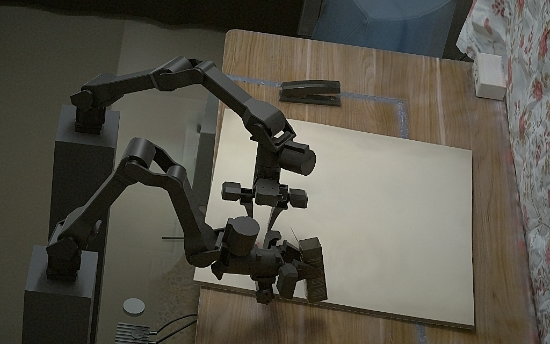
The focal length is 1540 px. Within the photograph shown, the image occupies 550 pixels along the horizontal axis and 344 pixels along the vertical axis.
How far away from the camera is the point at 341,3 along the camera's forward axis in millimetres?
5171

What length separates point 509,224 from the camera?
11.867 ft

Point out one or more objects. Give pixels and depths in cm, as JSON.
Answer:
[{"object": "black box", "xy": [311, 251], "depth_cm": 317.9}, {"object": "black stapler", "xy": [293, 94], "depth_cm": 384.0}, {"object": "white socket box", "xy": [483, 66], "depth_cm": 401.3}]

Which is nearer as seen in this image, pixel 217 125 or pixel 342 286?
pixel 342 286

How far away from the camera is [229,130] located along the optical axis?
12.176 feet

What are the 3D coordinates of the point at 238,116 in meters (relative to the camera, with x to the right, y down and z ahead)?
(-0.090, -0.134, 3.755)

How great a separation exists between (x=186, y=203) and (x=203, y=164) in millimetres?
1633

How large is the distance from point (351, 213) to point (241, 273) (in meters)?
0.462

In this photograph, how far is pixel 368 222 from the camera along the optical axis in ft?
11.573

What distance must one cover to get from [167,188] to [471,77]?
49.77 inches

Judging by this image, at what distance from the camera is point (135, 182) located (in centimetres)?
304.8

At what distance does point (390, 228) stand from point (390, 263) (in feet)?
0.387

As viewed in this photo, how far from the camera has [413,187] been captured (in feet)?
11.967

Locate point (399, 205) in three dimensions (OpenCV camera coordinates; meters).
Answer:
(0.291, 0.078, 3.591)

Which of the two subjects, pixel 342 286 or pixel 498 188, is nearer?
pixel 342 286

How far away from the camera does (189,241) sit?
3130 mm

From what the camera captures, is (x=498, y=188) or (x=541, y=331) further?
(x=498, y=188)

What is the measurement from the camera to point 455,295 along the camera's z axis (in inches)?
133.10
